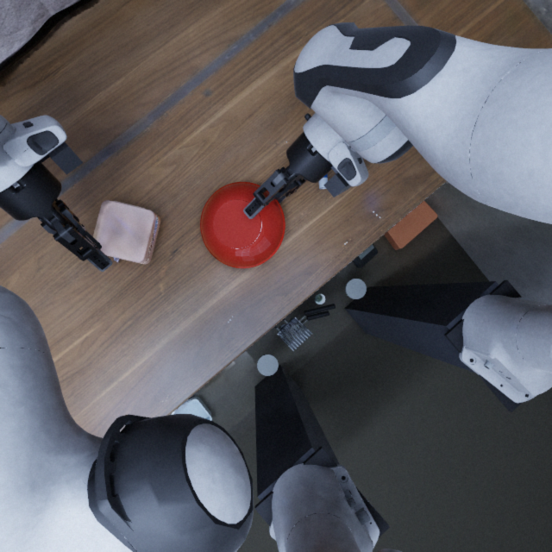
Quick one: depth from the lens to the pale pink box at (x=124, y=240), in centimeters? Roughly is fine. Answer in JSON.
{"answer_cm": 69}

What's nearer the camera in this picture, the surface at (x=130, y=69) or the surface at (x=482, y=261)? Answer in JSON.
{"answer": "surface at (x=130, y=69)"}

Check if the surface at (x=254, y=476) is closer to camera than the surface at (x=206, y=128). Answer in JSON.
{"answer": false}

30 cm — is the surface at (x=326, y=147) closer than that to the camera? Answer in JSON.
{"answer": false}

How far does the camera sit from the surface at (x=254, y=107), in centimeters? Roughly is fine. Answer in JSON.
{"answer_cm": 77}

